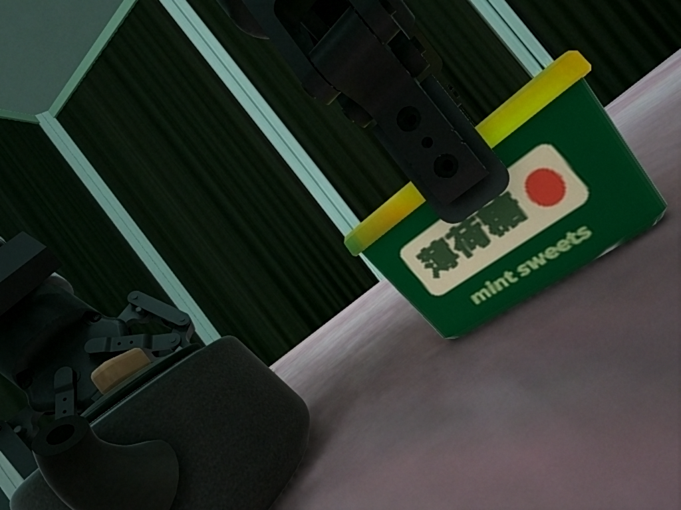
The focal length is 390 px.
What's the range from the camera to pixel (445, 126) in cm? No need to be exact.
10 cm
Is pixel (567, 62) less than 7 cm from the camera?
nope
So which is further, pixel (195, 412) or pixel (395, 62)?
pixel (195, 412)
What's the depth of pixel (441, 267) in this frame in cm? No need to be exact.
13 cm
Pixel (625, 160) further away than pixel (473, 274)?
nope
